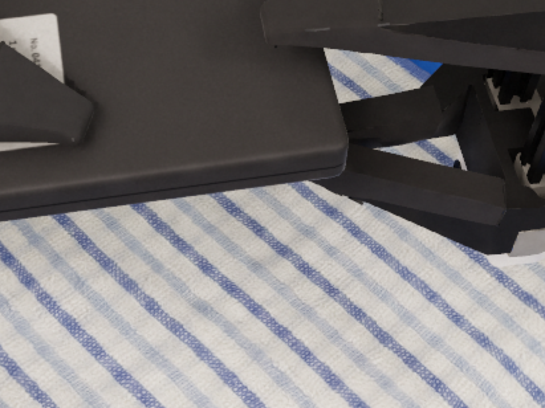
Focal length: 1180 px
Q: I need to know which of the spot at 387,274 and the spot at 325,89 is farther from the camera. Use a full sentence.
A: Measured from the camera, the farther of the spot at 387,274 and the spot at 325,89 is the spot at 387,274.
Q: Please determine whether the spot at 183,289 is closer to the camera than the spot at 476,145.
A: no
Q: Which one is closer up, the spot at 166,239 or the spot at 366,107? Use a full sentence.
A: Comparing the spot at 166,239 and the spot at 366,107, the smaller distance from the camera belongs to the spot at 366,107.
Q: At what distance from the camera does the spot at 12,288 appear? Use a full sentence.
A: Looking through the camera, the spot at 12,288 is about 444mm away.
